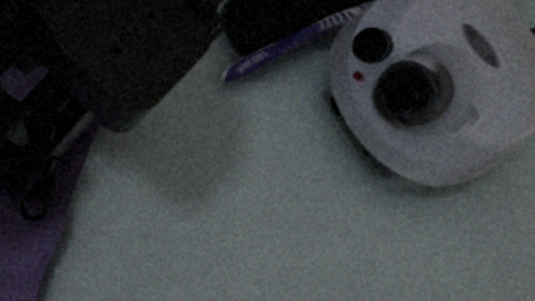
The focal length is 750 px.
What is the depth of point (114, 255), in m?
0.436
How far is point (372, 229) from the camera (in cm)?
49.2
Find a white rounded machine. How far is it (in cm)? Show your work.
Position in the image: (486, 76)
Endpoints: (350, 141), (523, 21)
Span in pixels = sqrt((523 - 350)^2 + (141 - 21)^2) = 211 px
Physical span: about 13.9 cm
Depth = focal length * physical span / span in pixels = 750 * 13.9 / 211 = 49.4 cm
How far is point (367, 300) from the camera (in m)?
0.468
